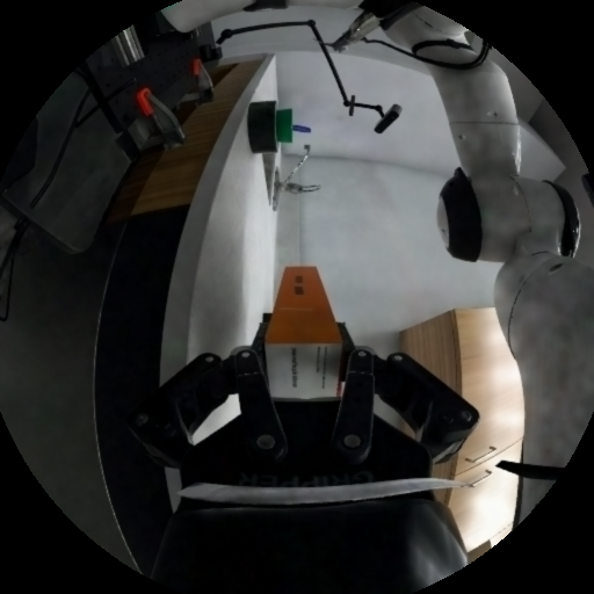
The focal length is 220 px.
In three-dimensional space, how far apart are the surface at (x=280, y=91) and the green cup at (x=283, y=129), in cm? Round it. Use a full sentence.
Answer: Between the surface at (x=280, y=91) and the green cup at (x=283, y=129), the distance is 76 cm.
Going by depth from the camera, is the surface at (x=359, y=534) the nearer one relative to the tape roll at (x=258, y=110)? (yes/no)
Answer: Yes.
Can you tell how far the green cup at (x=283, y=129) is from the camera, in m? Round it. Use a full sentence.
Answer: Along the camera's viewing axis, the green cup at (x=283, y=129) is 0.33 m out.
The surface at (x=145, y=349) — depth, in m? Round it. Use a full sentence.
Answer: In this image, the depth of the surface at (x=145, y=349) is roughly 0.18 m.
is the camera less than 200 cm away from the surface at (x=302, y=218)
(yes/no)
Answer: Yes.
